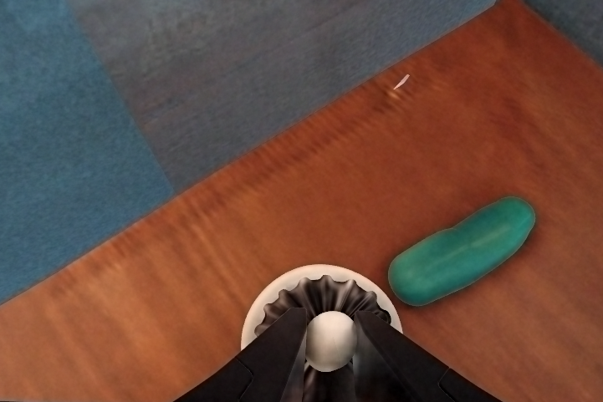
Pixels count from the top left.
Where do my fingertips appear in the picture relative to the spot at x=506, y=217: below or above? Below
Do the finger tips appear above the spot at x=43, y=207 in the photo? No
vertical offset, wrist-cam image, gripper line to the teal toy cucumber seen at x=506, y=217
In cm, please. Up: 1.0 centimetres
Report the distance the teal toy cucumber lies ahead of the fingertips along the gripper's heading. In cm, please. 7.2 centimetres
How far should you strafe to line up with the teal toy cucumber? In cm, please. Right: 7.8 centimetres
